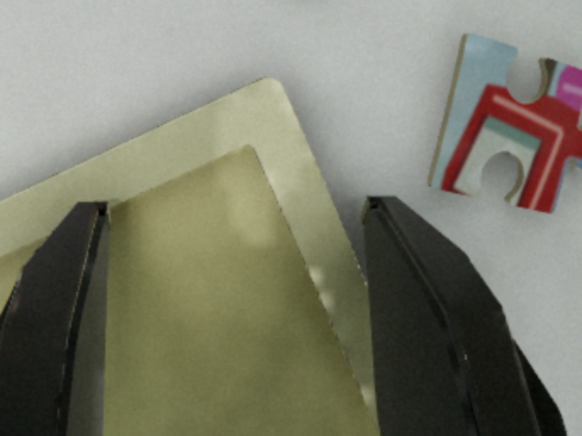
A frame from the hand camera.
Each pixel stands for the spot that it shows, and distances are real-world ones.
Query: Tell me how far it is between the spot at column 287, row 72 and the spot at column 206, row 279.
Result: 4.0 cm
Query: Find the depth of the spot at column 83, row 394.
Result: 6.7 cm
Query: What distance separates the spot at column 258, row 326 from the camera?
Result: 11.6 cm
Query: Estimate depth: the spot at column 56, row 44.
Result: 9.9 cm
